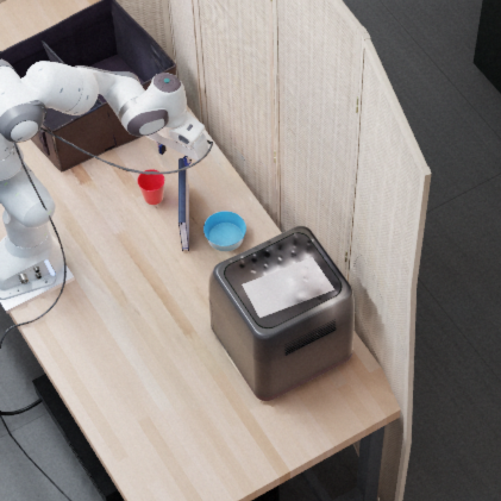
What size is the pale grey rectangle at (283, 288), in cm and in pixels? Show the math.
True size ≈ 19.7 cm
Edges: (251, 301), (323, 273)
Apparent size = √((323 − 251)² + (301 − 273)²) = 77 px
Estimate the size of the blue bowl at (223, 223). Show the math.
True size ≈ 11.8 cm
Edges: (203, 230), (246, 230)
Apparent size = 246 − 203 = 43 px
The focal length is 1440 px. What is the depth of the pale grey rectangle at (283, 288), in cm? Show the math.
Distance = focal length × true size / apparent size = 1440 × 19.7 / 77 = 368.4 cm
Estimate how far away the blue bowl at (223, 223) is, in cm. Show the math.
Distance = focal length × true size / apparent size = 1440 × 11.8 / 43 = 395.2 cm
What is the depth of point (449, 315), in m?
4.883
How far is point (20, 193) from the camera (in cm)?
360.2
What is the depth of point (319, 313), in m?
3.579
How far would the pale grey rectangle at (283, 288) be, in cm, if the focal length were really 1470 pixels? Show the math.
Distance = focal length × true size / apparent size = 1470 × 19.7 / 77 = 376.1 cm
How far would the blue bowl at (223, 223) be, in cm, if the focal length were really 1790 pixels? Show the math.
Distance = focal length × true size / apparent size = 1790 × 11.8 / 43 = 491.2 cm
